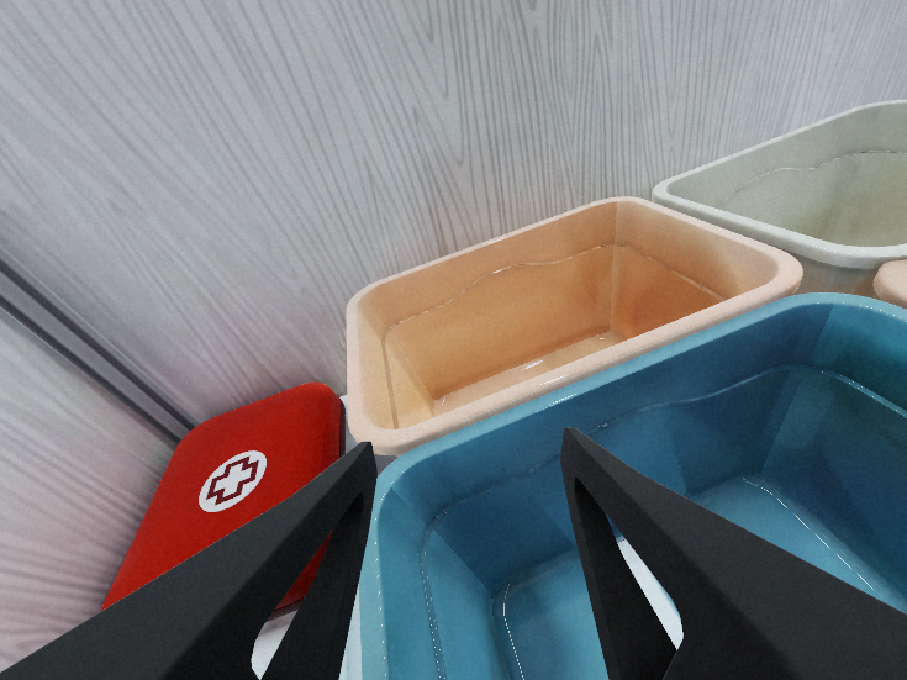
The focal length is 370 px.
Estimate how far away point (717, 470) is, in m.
0.30
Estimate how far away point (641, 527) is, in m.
0.07
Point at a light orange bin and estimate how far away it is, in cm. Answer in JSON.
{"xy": [560, 288], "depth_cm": 43.8}
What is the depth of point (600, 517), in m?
0.10
